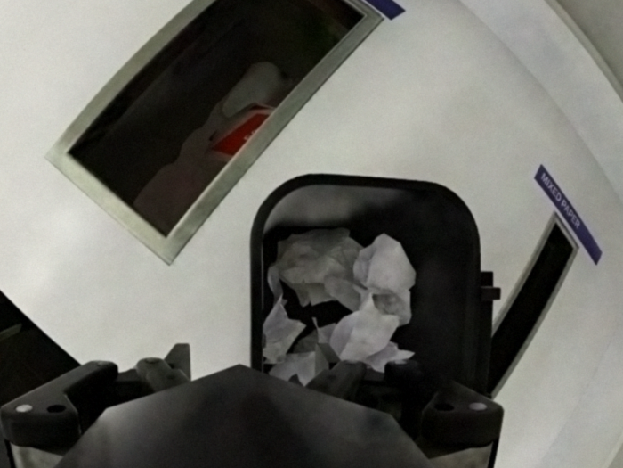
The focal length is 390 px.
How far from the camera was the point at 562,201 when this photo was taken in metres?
0.432

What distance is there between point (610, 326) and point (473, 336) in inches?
17.93

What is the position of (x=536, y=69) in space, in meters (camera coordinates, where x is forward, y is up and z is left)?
(0.423, 0.217, -0.303)

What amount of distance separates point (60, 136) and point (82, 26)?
0.126 metres

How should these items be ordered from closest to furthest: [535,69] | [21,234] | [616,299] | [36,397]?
1. [36,397]
2. [21,234]
3. [535,69]
4. [616,299]

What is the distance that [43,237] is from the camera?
296 mm

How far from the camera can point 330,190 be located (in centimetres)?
19.9

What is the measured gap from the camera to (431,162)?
0.387 metres

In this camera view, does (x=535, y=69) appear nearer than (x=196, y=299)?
No

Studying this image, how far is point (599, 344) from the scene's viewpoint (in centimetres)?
45.1

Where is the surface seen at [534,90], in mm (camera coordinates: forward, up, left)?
(434, 191, -301)

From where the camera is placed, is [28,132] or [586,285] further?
[586,285]

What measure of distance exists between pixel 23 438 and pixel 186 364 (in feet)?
0.318

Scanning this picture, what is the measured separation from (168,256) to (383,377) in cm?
24.2

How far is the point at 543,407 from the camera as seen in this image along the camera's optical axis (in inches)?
16.56

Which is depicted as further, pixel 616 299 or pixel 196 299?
pixel 616 299

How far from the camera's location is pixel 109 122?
13.39 inches

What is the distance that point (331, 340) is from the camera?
0.837 feet

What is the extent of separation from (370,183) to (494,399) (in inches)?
14.13

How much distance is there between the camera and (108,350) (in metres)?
0.306

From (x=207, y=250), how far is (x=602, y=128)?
0.521 meters

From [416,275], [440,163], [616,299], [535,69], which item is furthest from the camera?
[616,299]

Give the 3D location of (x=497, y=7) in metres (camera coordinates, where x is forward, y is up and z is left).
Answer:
(0.385, 0.278, -0.237)
